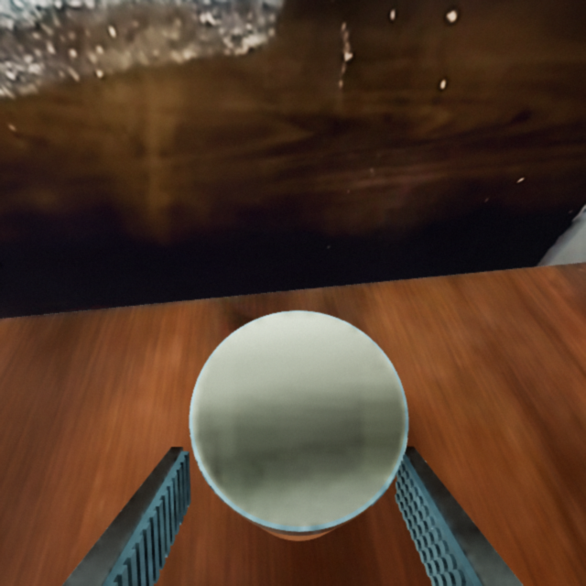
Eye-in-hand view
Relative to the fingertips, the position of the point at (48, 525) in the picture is lower.
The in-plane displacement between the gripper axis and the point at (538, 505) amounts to 14.4cm right and 5.6cm down.
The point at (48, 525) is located 15.8cm from the end effector's fingertips.
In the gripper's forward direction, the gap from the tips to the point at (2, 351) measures 11.5cm.
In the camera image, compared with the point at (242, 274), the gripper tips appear lower.
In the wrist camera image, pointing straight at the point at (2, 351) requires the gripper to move up.
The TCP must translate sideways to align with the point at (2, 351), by 23.2cm left.
